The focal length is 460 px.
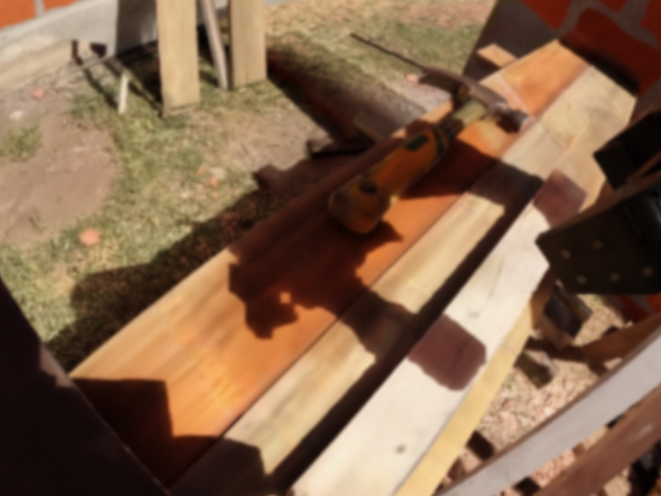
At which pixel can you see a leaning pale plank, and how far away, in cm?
(174, 40), 136.7 cm

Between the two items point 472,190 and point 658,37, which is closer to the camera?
point 472,190

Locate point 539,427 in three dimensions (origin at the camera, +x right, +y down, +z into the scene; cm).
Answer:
(36.4, 30.6, 68.8)

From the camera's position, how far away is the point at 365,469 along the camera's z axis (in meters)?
0.23

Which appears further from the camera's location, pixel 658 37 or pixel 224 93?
pixel 224 93

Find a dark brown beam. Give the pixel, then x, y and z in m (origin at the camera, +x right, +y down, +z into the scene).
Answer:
(59,467), at (-0.119, 0.091, 0.157)

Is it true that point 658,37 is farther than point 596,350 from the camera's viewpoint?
No

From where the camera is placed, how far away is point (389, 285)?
0.34 meters

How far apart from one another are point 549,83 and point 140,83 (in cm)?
140.5

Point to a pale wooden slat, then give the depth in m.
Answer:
(450, 345), 0.292 m

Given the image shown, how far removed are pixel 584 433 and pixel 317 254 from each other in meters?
0.59

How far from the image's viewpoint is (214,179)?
1.30 metres

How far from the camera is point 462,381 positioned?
0.28 meters

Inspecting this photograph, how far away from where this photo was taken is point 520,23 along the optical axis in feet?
3.62

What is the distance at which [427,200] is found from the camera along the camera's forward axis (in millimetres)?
410

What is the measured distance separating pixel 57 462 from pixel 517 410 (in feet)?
3.62

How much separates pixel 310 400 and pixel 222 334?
0.07 meters

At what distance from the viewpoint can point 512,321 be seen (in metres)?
0.32

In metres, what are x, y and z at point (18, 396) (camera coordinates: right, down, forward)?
(-0.147, 0.064, 0.170)

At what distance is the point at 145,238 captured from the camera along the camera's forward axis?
1.14m
